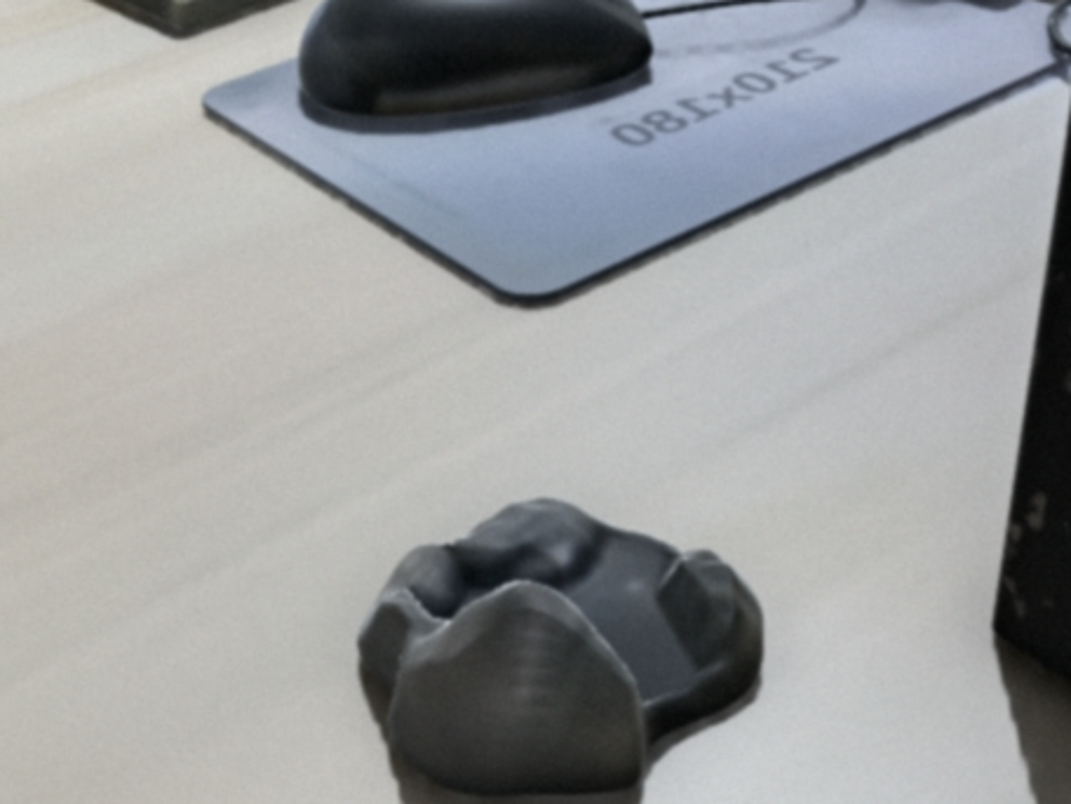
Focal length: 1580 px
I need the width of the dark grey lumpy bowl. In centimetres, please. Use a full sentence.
The dark grey lumpy bowl has a width of 6.4 centimeters.
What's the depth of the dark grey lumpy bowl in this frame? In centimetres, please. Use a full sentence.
Along the camera's viewing axis, the dark grey lumpy bowl is 23.1 centimeters out.
